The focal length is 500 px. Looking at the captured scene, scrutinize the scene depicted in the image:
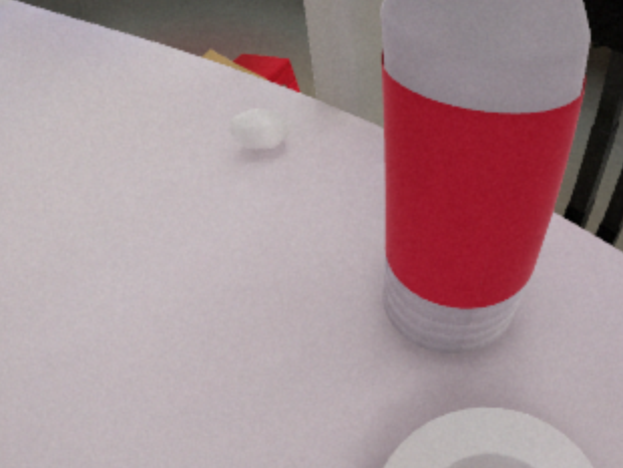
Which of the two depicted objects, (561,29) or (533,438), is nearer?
(561,29)

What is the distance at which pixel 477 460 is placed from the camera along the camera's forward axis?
150 mm

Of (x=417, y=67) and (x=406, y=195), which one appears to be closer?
(x=417, y=67)

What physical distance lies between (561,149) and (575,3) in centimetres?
4.4

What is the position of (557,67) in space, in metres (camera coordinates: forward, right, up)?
(0.112, 0.064, 0.043)

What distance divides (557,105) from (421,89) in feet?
0.126

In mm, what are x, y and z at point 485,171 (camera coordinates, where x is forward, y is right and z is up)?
(134, 49, 18)

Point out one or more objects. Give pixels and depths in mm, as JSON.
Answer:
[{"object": "bottle", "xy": [465, 260], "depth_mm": 160}]

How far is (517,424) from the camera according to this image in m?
0.150

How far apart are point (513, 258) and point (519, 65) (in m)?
0.073

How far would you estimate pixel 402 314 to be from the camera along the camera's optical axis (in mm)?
204

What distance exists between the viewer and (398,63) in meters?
0.131

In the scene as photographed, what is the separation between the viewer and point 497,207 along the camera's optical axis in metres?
0.142

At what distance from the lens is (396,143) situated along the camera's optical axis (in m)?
0.150

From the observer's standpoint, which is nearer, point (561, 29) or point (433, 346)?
point (561, 29)

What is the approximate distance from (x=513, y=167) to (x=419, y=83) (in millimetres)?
35

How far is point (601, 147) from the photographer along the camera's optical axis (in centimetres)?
94.6

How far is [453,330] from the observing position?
7.50 inches
